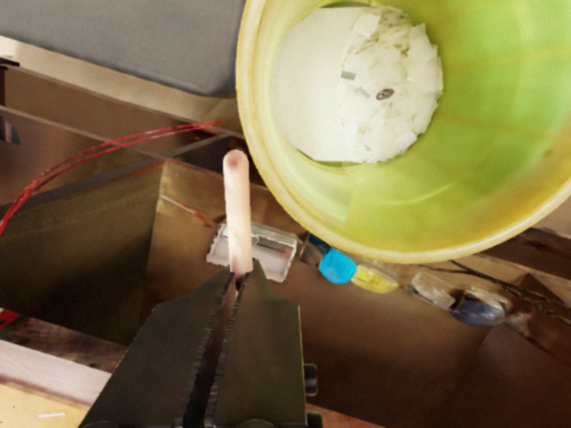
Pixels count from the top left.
**Need depth of point [206, 283] from the camera.**
Depth: 7.7 centimeters.

**Which one is less deep in the scene, the small wooden stick at [237, 258] or the dark cables at [467, 272]?**
It's the small wooden stick.

**What distance separates point [206, 283] from the dark cables at [467, 272]?**
Roughly 40.7 centimeters.

**Guess how far point [351, 112] is from the lens.**
Roughly 47.6 centimeters from the viewpoint.

**So how far away from us is point [558, 120] in this picture?**
26.3 centimeters or so.

**How far is point [284, 61] away from point [562, 154]?**
I'd say 36.0 centimeters.

**Camera distance of point [562, 154]?**
It's roughly 25.2 centimeters from the lens.

